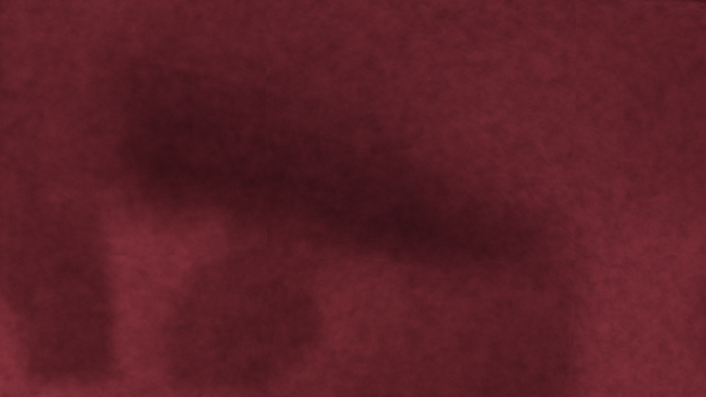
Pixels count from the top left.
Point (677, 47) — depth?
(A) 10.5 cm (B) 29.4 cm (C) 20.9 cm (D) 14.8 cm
A
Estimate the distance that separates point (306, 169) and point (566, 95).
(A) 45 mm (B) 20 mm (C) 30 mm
A
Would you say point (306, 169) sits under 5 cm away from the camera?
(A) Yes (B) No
B
